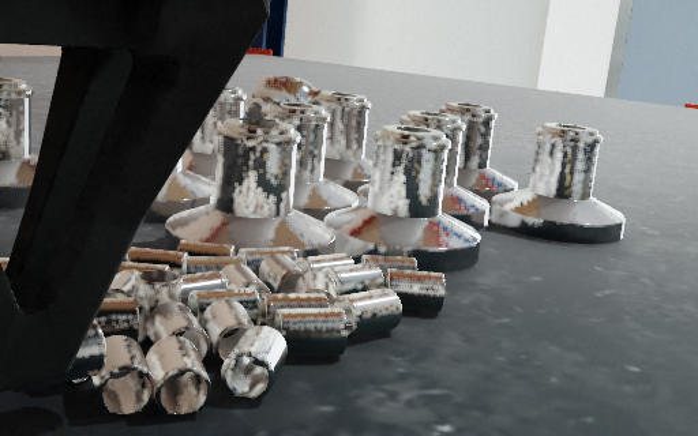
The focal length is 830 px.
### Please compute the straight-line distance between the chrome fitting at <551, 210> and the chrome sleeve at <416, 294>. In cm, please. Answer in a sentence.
A string stretched from the chrome fitting at <551, 210> to the chrome sleeve at <416, 294> would measure 12.3 centimetres.

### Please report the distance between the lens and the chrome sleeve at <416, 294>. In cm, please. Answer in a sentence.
The estimated depth of the chrome sleeve at <416, 294> from the camera is 23.1 centimetres.

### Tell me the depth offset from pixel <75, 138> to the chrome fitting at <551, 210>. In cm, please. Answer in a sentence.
The front-to-back separation from pixel <75, 138> back to the chrome fitting at <551, 210> is 18.1 centimetres.

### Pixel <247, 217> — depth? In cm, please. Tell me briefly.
The distance between the lens and pixel <247, 217> is 26.1 centimetres.

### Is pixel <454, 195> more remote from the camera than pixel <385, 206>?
yes

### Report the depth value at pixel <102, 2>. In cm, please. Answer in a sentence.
The estimated depth of pixel <102, 2> from the camera is 12.4 centimetres.

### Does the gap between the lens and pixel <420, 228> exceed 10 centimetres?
yes

